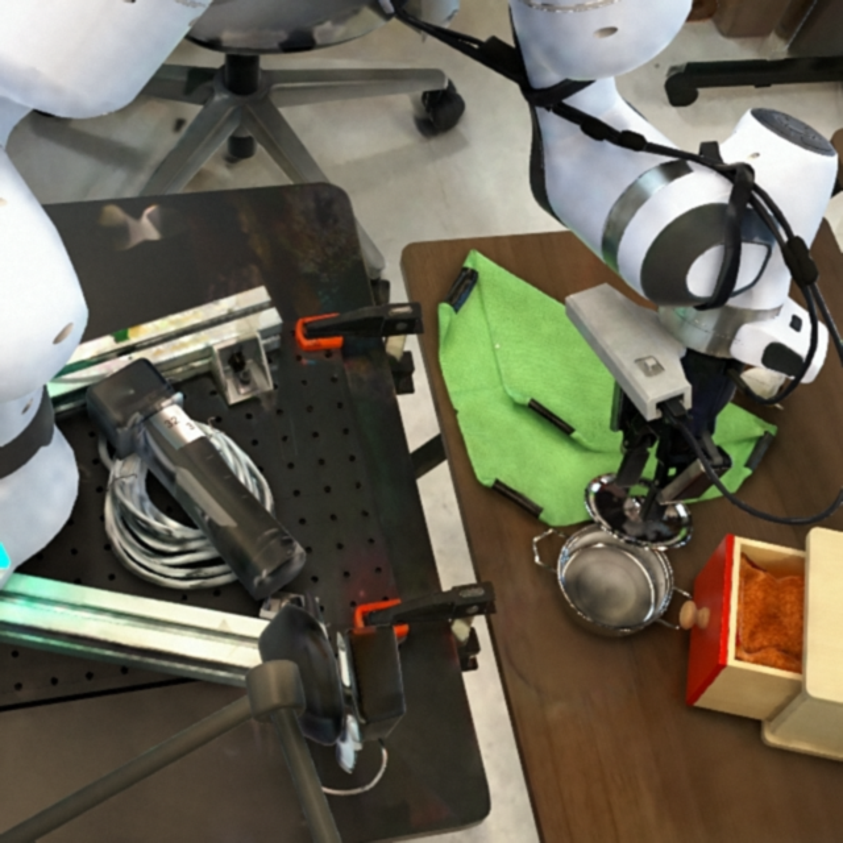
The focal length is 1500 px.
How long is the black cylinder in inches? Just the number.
7.2
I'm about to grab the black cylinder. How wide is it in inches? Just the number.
4.9
